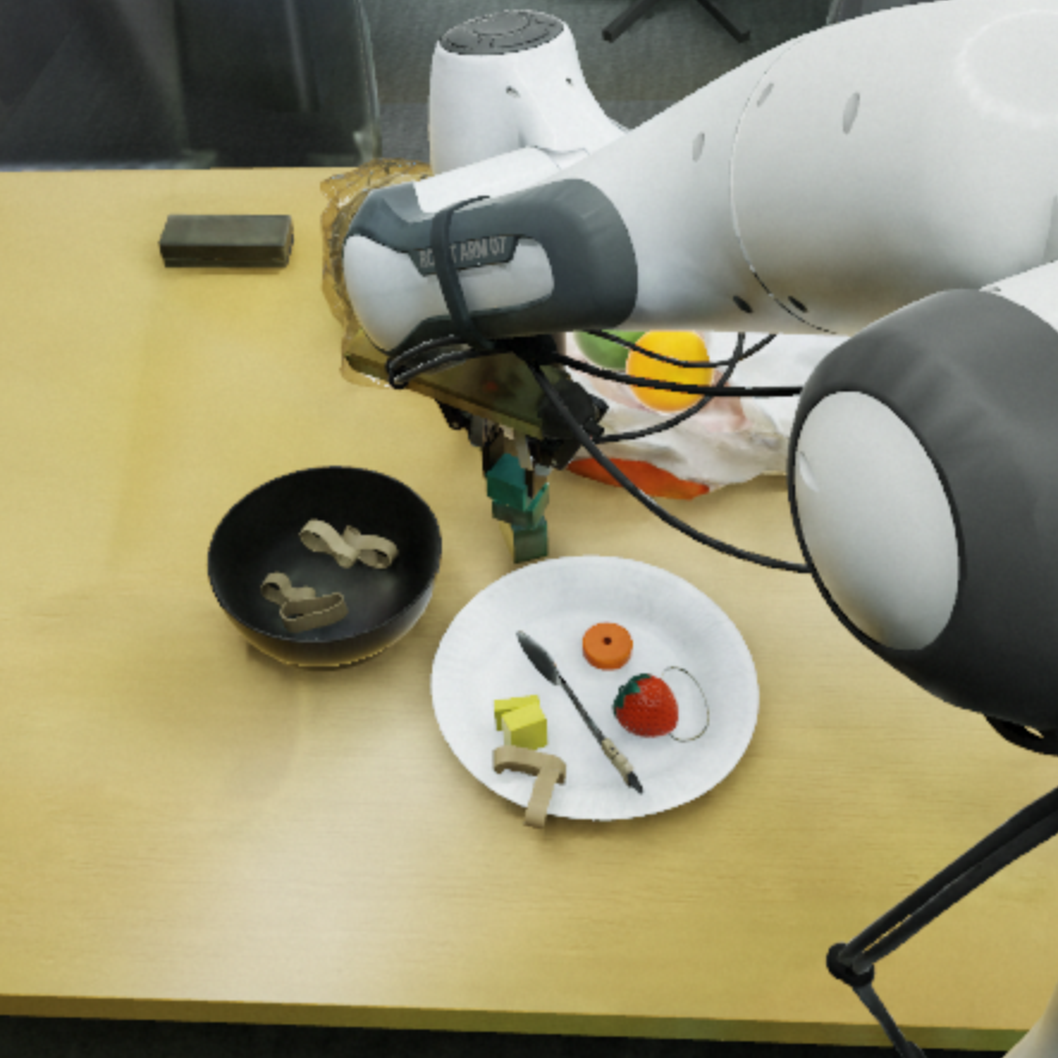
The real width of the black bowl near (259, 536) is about 17 cm.
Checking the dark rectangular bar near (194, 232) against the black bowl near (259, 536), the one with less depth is the black bowl.
